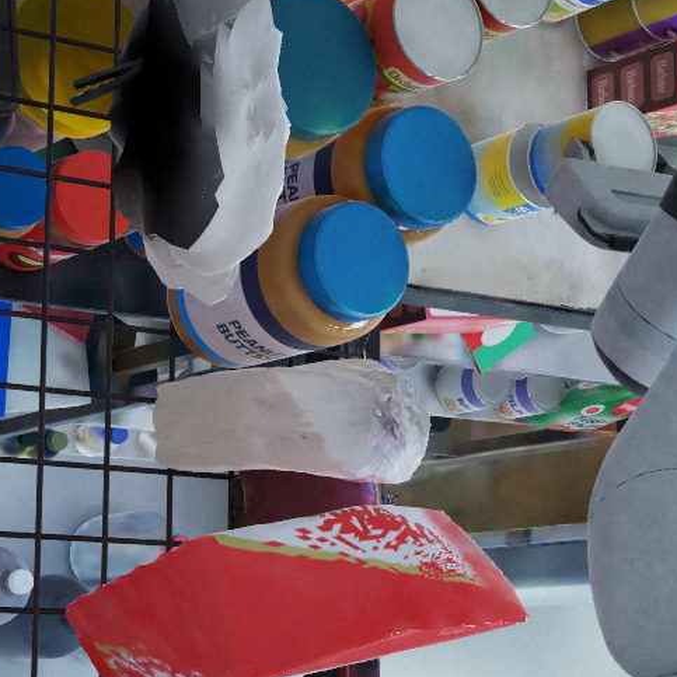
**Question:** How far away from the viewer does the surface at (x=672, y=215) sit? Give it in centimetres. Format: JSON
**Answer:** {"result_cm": 140}

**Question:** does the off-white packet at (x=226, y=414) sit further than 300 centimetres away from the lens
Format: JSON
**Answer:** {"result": false}

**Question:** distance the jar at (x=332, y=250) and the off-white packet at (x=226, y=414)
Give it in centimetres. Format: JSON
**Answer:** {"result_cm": 14}

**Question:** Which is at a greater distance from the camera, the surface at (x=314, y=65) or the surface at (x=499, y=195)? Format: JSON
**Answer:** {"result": "surface at (x=499, y=195)"}

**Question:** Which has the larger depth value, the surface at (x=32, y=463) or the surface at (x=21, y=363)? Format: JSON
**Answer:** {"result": "surface at (x=21, y=363)"}

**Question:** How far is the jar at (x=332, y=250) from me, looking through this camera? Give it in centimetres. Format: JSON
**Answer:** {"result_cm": 144}

